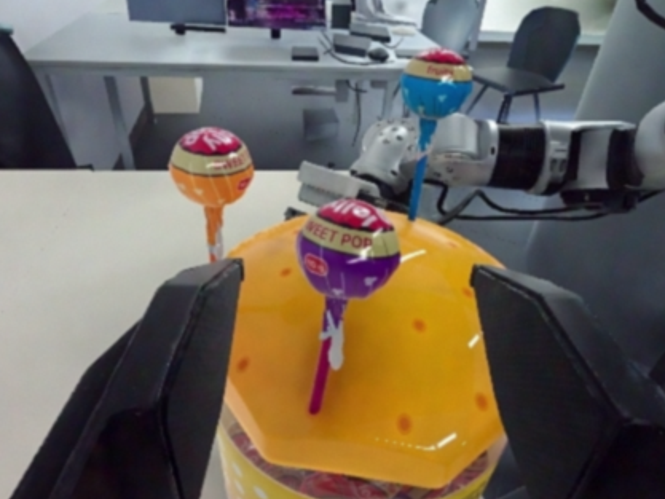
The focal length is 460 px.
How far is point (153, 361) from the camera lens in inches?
2.36

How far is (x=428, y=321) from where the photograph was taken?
162mm

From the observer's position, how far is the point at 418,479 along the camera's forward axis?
0.151 meters

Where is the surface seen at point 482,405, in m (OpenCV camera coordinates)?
(0.050, 0.052, 0.153)

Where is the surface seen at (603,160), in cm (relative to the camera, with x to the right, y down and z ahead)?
(22.5, -7.4, 38.5)

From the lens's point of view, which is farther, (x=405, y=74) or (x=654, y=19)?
(x=654, y=19)

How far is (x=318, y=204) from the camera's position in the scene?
1.121 ft

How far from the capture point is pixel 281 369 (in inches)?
6.12

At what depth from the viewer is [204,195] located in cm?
14.4

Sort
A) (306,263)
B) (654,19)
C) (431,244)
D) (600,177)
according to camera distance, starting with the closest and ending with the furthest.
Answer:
1. (306,263)
2. (431,244)
3. (654,19)
4. (600,177)

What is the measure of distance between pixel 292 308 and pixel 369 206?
6.8 centimetres

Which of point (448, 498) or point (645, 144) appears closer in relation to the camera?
point (448, 498)

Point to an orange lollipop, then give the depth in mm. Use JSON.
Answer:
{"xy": [227, 168], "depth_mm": 141}

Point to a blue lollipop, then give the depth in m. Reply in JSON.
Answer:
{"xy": [440, 82], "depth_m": 0.163}

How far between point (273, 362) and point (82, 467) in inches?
4.40

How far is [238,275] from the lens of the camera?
0.331 feet

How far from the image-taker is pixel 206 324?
0.243ft

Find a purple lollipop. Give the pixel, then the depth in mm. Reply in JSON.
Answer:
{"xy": [354, 233], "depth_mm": 105}

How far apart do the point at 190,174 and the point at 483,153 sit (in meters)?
0.329

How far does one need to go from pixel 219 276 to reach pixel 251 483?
138 millimetres
